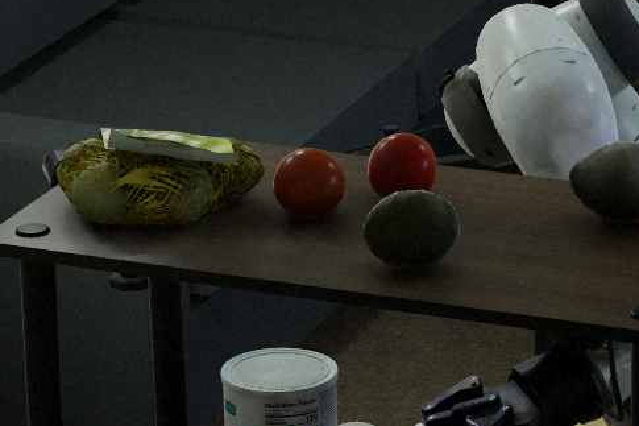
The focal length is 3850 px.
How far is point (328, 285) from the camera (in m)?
3.03
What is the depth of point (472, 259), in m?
3.08
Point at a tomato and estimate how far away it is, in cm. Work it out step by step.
Location: (295, 186)
Edges: (273, 183), (344, 183)
Span in the image = 344 - 273 = 71 px
Physical span ~ 5.9 cm
Distance from the camera = focal length * physical span / span in the image = 3850 * 5.9 / 71 = 319.9 cm
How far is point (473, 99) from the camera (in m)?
3.67
